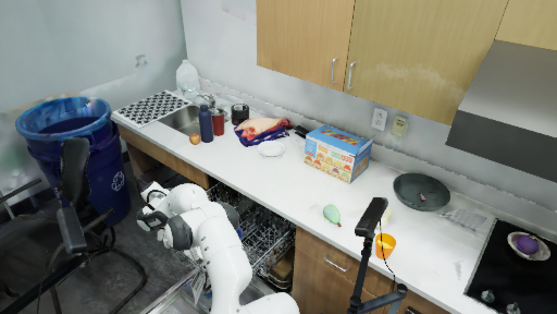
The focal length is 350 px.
What distance is the red tumbler near (220, 129) from the camera at, in m? A rough figure will do.
2.1
As seen in the photo, which lies farther from the camera: the wooden drawer near (323, 253) or point (74, 52)?
point (74, 52)
distance camera the crumpled cloth near (262, 122)
Use m. A rough figure will do.
2.1
Now determine: the dark round pan near (435, 190) or point (149, 120), which is farther from the camera?
point (149, 120)
Camera-to-point (87, 50) range, in m? A rough figure will do.
2.7
Kindly provide the distance between the colourful box near (344, 148) and the dark round pan near (435, 190). Use m. A rough figure will do.
0.5
Tell me the distance between the red tumbler near (220, 129) and the wooden drawer near (323, 253). Use m. A rough figure will do.
0.9
quick check: point (311, 112) or point (329, 166) closer to cam?
point (329, 166)
